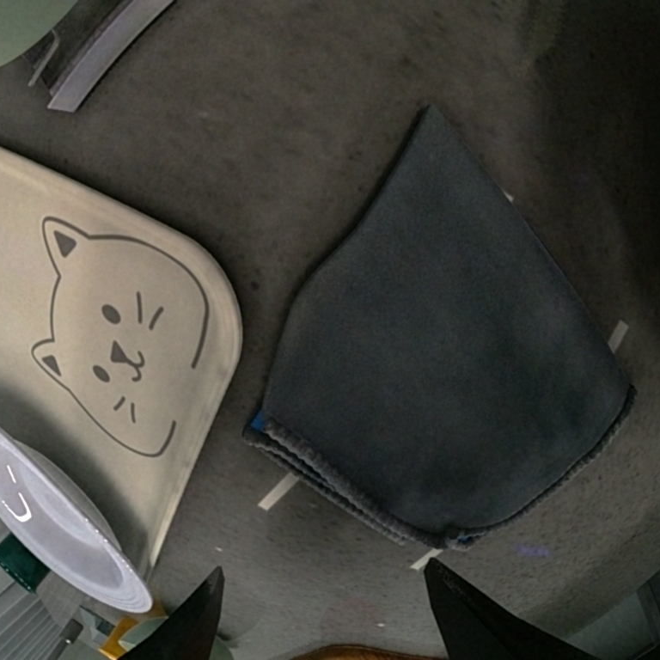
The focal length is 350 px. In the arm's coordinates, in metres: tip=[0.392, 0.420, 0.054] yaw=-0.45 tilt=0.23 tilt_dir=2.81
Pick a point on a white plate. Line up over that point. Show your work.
White plate: pixel (61, 540)
Spot straight below the gripper: (344, 486)
Error right in the picture: about -0.257 m
Error up in the picture: about -0.171 m
Picture right, in the arm's axes = (cos(yaw), sin(yaw)) = (cos(-0.45), sin(-0.45)) = (0.900, -0.435)
Picture up, in the arm's axes = (-sin(yaw), cos(yaw)) = (0.435, 0.900)
Move = error right * picture right + error up * picture up = -0.257 * (0.900, -0.435) + (-0.171) * (0.435, 0.900) = (-0.306, -0.042) m
New position = tip + move = (0.392, 0.420) + (-0.306, -0.042) = (0.086, 0.378) m
Distance to move = sqrt((-0.306)^2 + (-0.042)^2) = 0.309 m
Already lined up (within 0.02 m)? 0.309 >= 0.02, so no
